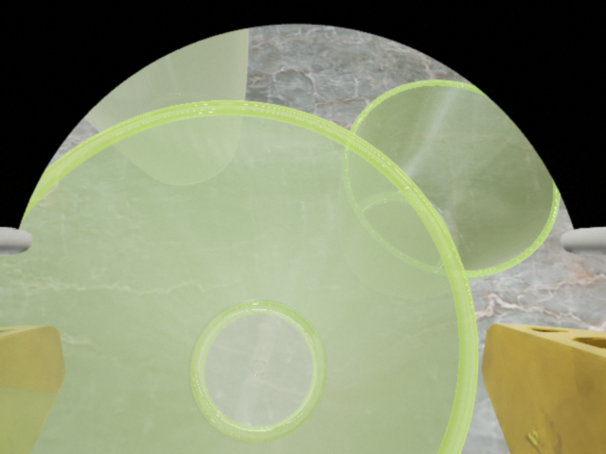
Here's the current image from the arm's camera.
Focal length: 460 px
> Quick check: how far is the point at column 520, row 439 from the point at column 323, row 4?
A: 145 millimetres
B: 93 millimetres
B
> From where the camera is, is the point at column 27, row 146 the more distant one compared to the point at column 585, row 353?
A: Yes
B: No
B
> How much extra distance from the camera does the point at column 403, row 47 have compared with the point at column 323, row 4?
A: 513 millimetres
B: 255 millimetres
B
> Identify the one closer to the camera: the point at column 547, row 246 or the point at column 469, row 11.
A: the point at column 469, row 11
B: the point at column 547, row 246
A
